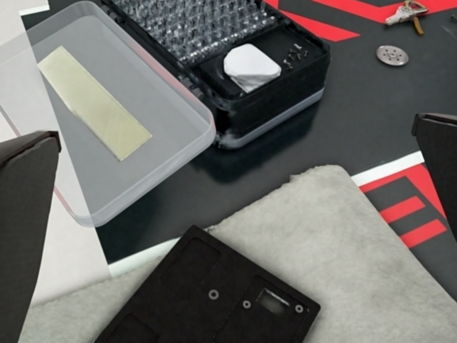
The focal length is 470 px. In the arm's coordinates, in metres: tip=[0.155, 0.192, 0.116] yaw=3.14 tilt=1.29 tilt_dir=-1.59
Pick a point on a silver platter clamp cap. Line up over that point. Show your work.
Silver platter clamp cap: at (393, 62)
Going straight down, the gripper lands at: (217, 321)
Offset right in the picture ~ 0.143 m
Offset up in the picture ~ 0.189 m
Picture right, in the arm's axes = (cos(yaw), sin(yaw)) = (cos(3.14), sin(3.14)) = (-1.000, 0.002)
Picture up, in the arm's axes = (-sin(yaw), cos(yaw)) = (-0.002, -1.000)
Move = offset right * picture right + offset up * picture up = 0.143 * (-1.000, 0.002) + 0.189 * (-0.002, -1.000) = (-0.143, -0.189) m
New position = tip + move = (0.155, 0.192) + (-0.143, -0.189) = (0.012, 0.003) m
Distance to move = sqrt((-0.143)**2 + (-0.189)**2) = 0.237 m
Lined up already (within 0.02 m)? 0.237 >= 0.02, so no
